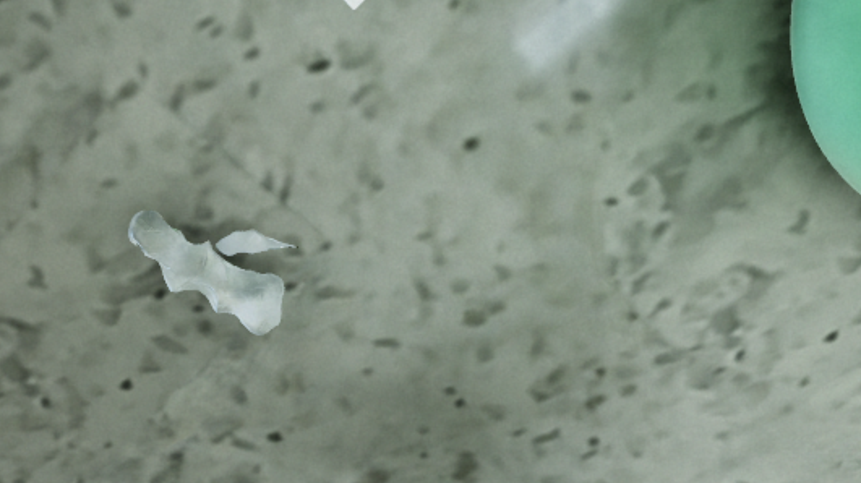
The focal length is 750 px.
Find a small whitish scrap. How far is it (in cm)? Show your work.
Position in the image: (260, 307)
Opposite edges: (128, 232), (281, 313)
Apparent size = √((281 − 128)² + (313 − 232)²) = 173 px
Real size ≈ 2.5 cm
Distance from the camera = focal length × real size / apparent size = 750 × 2.5 / 173 = 10.8 cm
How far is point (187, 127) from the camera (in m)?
0.10
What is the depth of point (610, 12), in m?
0.10
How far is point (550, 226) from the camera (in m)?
0.11
